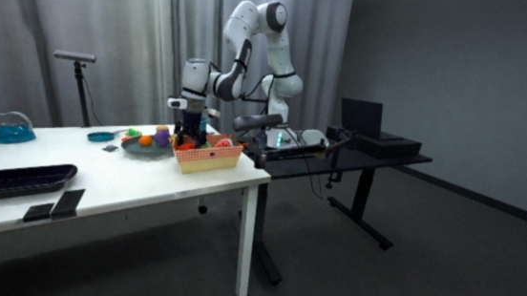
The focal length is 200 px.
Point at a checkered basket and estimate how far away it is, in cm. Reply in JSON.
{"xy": [201, 158], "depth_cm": 76.5}
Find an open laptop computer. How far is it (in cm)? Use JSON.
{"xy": [370, 124], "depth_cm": 130.8}
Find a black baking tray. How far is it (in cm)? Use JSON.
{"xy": [32, 179], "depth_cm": 63.8}
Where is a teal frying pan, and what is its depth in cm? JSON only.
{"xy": [99, 135], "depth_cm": 107.5}
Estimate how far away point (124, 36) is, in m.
1.607
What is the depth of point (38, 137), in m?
1.003
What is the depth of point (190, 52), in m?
1.854
